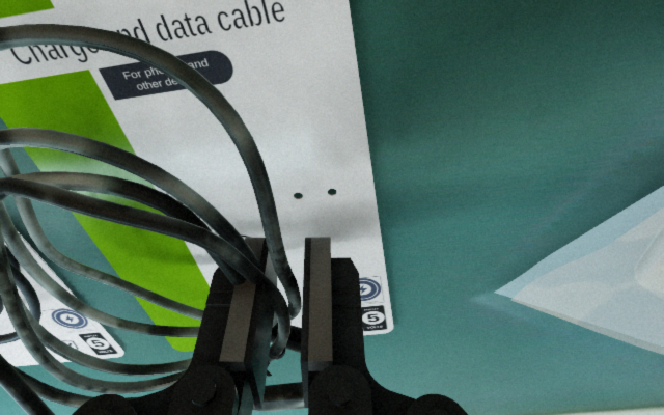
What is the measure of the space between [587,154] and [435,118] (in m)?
0.050

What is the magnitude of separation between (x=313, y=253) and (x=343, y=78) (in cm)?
4.6

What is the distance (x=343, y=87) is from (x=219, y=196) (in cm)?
5.5

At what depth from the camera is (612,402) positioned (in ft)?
0.839

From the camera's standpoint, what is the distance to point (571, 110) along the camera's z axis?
5.21 inches

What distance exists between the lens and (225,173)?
0.475 feet

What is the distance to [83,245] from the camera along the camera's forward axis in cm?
17.0

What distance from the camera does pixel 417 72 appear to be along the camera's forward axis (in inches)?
4.90

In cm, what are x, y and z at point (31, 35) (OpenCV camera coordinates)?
(-5.1, -2.9, 8.0)

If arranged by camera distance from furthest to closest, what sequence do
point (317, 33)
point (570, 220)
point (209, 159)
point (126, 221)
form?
point (570, 220), point (209, 159), point (317, 33), point (126, 221)

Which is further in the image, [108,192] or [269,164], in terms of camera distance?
[269,164]

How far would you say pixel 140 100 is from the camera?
127 mm

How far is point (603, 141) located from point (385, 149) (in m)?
0.064

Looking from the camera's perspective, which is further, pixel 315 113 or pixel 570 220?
pixel 570 220

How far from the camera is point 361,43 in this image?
0.391 feet

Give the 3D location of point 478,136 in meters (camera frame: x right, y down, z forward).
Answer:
(0.043, -0.021, 0.138)

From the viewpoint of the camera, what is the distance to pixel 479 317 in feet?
0.662
